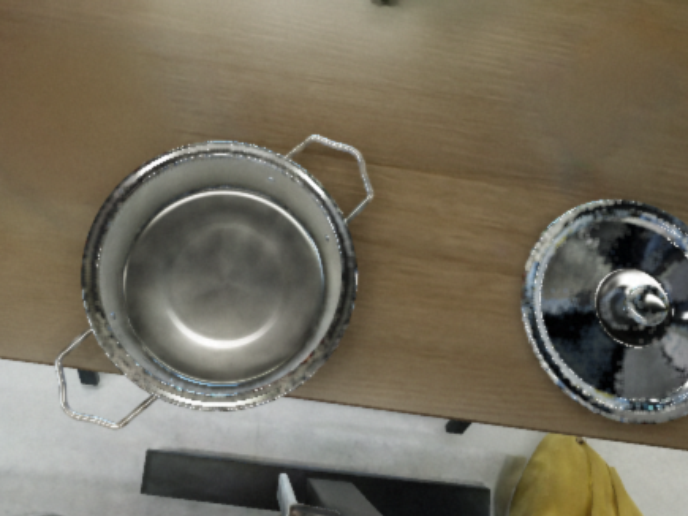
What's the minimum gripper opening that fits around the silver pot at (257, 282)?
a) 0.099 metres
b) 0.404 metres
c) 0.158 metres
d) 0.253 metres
a

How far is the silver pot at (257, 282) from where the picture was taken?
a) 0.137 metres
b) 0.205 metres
b

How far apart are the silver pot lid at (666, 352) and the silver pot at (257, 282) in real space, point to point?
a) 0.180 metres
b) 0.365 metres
a

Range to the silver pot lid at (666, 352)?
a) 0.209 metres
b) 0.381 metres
a

